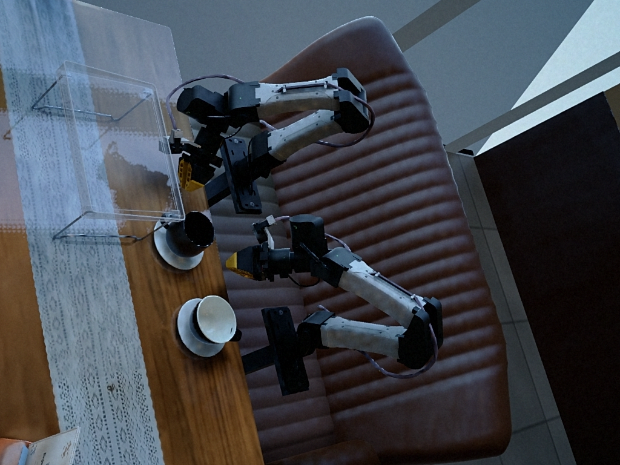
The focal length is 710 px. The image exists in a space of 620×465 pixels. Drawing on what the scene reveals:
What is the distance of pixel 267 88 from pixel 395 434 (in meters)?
1.12

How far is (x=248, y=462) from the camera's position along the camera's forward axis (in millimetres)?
1516

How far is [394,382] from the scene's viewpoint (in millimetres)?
2179

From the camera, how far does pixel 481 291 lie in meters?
2.19

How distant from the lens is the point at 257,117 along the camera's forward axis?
1557 mm

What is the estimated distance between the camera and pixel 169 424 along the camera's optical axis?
1414 mm

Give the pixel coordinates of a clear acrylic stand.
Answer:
[97, 115]

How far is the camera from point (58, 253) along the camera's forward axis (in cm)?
138.1

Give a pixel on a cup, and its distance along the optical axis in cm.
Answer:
(220, 324), 156.2 cm

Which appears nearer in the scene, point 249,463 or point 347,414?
point 249,463

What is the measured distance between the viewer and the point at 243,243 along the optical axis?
2230mm

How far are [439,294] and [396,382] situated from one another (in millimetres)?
300

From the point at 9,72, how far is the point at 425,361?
1.03m

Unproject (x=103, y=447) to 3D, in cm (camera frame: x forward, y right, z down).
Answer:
(130.0, -37.7, 39.1)

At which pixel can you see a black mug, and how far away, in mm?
(187,241), 1517 mm

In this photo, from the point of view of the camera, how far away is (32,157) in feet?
4.66

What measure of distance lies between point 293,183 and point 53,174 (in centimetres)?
110.8

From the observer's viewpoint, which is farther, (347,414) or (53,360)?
(347,414)

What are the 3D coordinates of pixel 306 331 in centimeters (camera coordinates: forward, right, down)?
(159.8, -0.7, 22.2)

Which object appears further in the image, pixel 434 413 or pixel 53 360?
pixel 434 413
